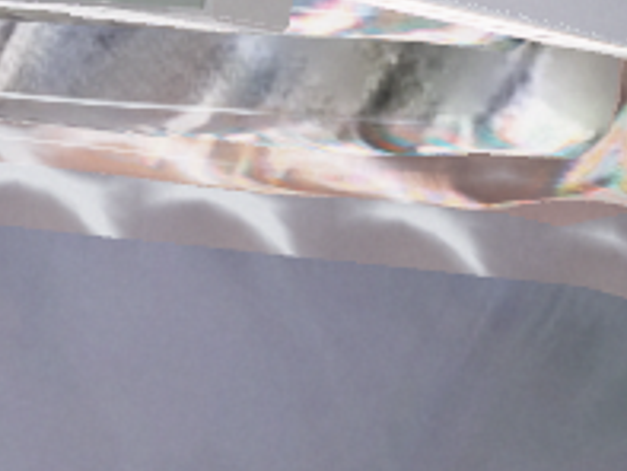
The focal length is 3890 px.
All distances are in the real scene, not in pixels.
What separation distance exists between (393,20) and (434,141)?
0.069 m

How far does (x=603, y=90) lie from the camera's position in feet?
4.214

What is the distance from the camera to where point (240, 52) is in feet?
4.353

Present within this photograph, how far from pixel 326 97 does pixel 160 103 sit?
6.6cm

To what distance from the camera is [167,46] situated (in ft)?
4.406

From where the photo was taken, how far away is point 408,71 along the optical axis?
1.296m

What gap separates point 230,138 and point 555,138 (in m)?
0.129

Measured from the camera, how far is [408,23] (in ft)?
4.069

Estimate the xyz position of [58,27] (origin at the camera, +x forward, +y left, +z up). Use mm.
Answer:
(1366, 89, 73)

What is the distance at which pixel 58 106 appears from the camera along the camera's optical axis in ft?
4.485

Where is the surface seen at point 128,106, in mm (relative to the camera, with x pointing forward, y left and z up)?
(1351, 64, 45)

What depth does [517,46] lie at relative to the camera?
126.3 centimetres

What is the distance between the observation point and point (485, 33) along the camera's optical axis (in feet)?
4.084

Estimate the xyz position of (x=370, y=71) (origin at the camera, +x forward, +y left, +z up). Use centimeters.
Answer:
(130.4, -1.9, 5.5)

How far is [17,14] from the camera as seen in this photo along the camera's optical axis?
4.354ft
